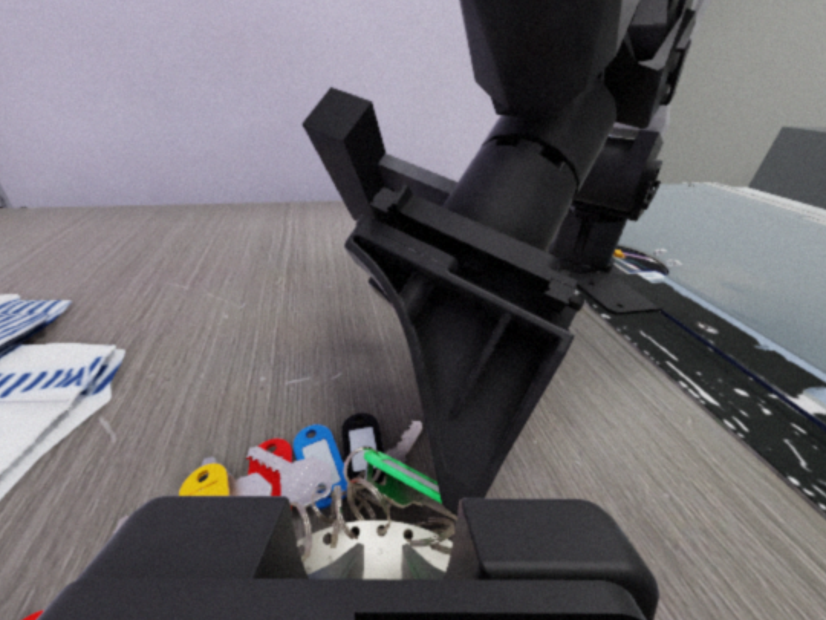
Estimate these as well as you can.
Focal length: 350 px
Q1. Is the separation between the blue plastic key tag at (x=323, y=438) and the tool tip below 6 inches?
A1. Yes

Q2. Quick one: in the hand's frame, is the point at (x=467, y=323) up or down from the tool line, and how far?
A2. Up: 3.2 inches

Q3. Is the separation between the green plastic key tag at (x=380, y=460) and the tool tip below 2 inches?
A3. Yes

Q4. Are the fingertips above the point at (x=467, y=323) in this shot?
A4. No

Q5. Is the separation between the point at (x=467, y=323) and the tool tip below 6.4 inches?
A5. Yes

